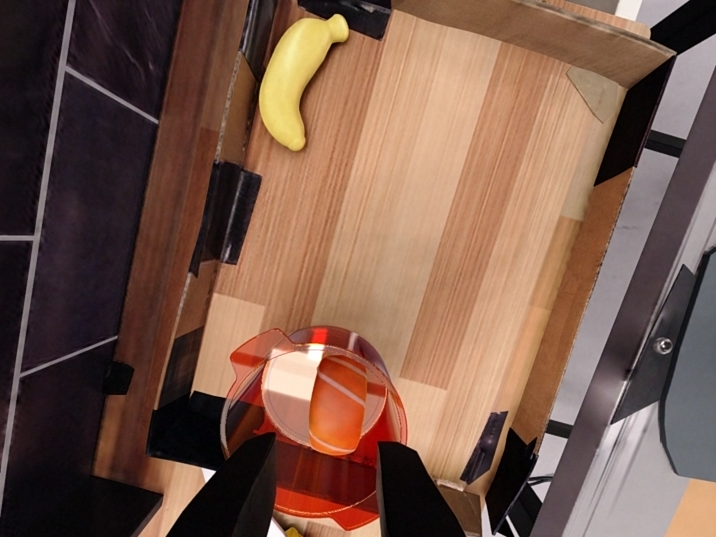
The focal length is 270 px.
- What's the range from the camera to the point at x=49, y=418 (cm)? Roughly is fine. Tell me briefly.
- I'd estimate 13 centimeters.
- How far off is the point at x=700, y=254 from whoever took this picture (cm)? Roughly is fine. Tell me briefly.
- 15 centimeters.
- Checking: how far is the yellow toy banana near x=290, y=63 from my camera right now (cm)? Roughly is fine. Tell me briefly.
- Its depth is about 13 centimeters.
